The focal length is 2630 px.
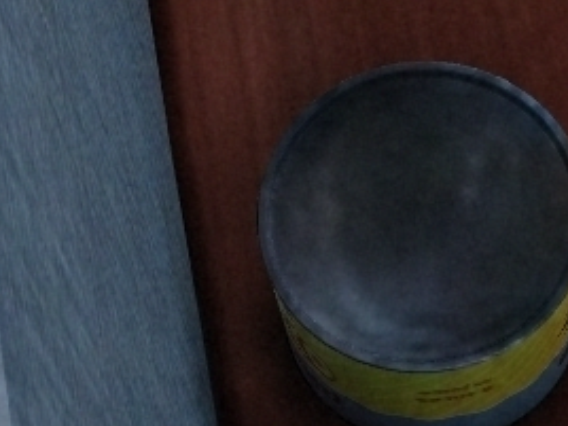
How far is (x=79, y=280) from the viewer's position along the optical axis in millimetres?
342

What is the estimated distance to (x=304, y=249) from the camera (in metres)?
0.514

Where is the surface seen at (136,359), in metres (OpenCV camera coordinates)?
(-0.023, 0.023, 0.404)

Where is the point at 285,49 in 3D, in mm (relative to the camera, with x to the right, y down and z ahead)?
(0, -37, 589)

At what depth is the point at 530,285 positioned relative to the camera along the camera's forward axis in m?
0.508

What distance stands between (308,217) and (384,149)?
2.1 cm

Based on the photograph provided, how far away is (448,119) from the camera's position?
0.521 meters

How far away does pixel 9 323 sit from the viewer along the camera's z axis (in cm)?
26.7

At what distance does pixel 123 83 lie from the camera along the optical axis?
484 mm

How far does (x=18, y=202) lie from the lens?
293mm

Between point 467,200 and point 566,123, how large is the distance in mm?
69

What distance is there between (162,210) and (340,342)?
4.6cm

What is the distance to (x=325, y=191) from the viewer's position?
518 mm

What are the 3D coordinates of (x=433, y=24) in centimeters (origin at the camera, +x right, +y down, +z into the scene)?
(3.3, -4.2, 58.8)

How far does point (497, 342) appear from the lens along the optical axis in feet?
1.652
